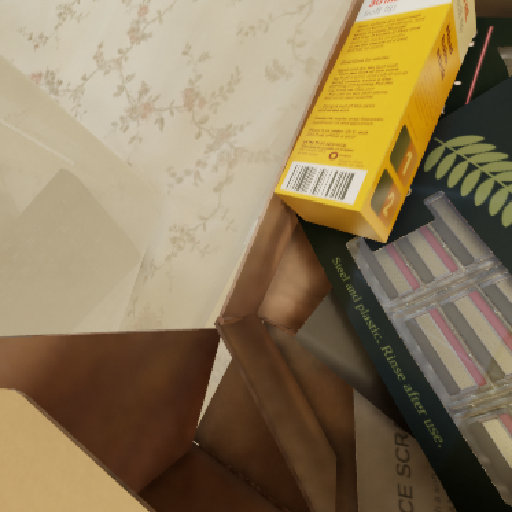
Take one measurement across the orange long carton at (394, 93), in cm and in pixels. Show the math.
True size ≈ 6.1 cm
Endpoints: (333, 67), (440, 113)
Size in the image = sqrt((440 - 333)^2 + (113 - 67)^2) = 116 px
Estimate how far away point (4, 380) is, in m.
0.113
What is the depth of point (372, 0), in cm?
19.4
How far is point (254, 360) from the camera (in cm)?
19.7
